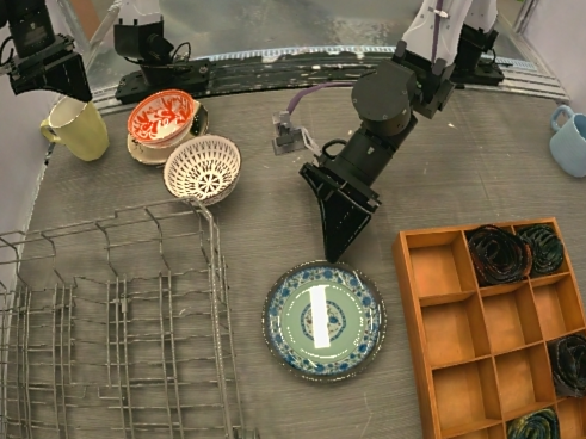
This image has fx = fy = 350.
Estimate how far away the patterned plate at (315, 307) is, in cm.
43.5
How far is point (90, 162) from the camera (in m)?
0.521
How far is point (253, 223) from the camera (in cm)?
48.2
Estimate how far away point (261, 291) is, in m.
0.441
